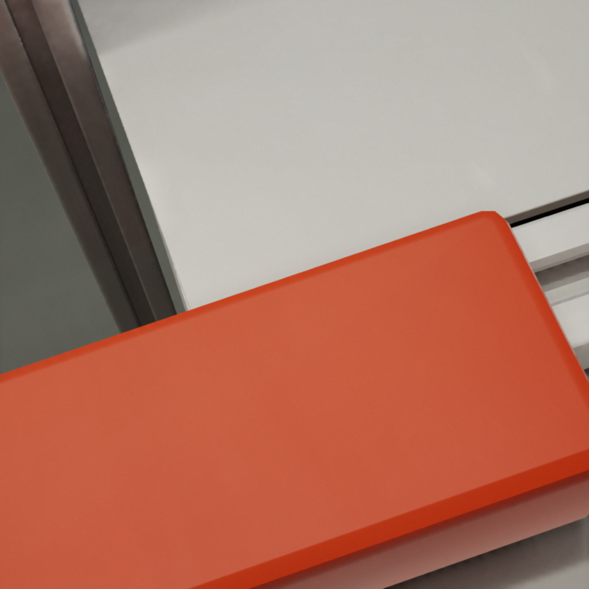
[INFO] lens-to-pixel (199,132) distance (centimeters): 31.7
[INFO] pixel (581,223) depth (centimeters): 28.2
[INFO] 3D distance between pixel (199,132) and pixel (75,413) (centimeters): 12.8
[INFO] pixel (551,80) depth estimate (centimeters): 31.6
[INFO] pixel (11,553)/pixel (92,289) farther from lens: pixel (92,289)
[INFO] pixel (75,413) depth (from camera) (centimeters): 21.9
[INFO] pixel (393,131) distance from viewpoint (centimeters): 31.0
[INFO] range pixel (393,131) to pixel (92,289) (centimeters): 97.5
